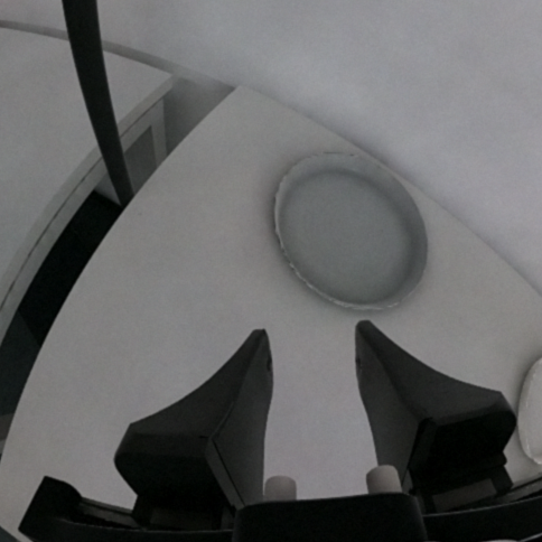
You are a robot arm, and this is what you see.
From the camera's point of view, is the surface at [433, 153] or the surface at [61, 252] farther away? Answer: surface at [61, 252]
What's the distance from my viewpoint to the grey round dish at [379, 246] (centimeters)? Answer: 33.3
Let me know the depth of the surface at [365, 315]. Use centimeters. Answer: 31.0
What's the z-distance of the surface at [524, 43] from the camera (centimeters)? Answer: 15.5
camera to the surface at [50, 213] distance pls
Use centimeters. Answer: 28.0
